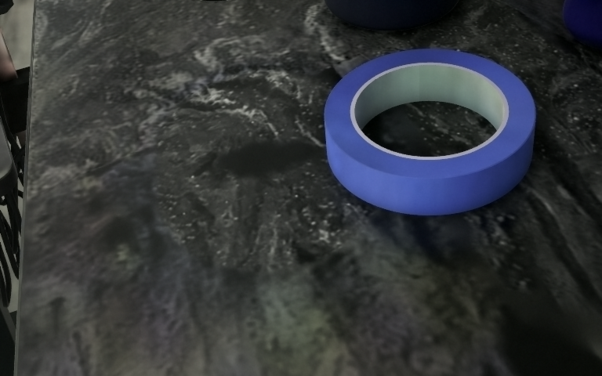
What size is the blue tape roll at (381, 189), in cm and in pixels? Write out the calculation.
Physical span ≈ 10.2 cm
Edge pixels: (325, 131), (534, 131)
Span in pixels = 534 − 325 = 209 px
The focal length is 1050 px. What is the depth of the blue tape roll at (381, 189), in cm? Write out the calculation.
Distance from the camera = focal length × physical span ÷ span in pixels = 1050 × 10.2 ÷ 209 = 51.2 cm
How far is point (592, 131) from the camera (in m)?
0.547
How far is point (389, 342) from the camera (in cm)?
45.3
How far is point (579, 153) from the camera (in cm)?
53.5
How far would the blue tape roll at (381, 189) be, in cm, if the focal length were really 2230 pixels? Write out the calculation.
Distance from the camera = focal length × physical span ÷ span in pixels = 2230 × 10.2 ÷ 209 = 108.8 cm
